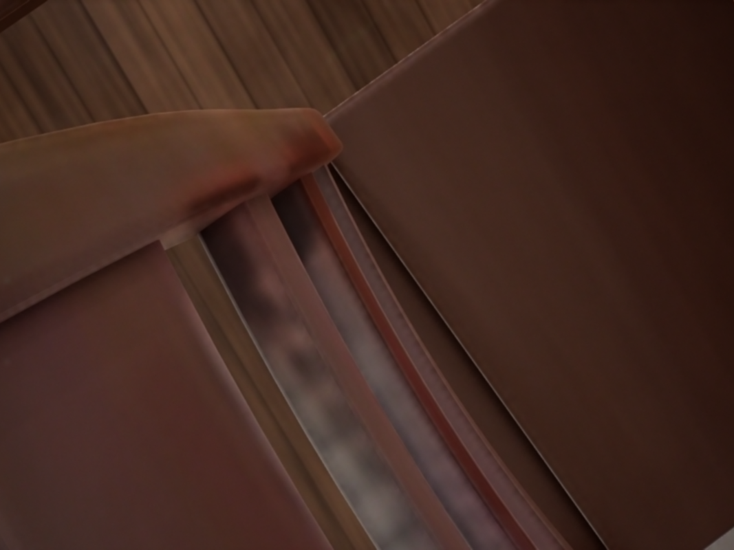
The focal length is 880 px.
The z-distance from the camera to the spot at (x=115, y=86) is 1.017 m.
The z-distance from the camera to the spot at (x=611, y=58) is 0.595 m.
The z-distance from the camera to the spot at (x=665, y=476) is 0.621 m.
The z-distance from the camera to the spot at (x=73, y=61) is 1.011 m.
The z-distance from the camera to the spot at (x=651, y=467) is 0.620 m.
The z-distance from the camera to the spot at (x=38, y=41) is 1.007 m.
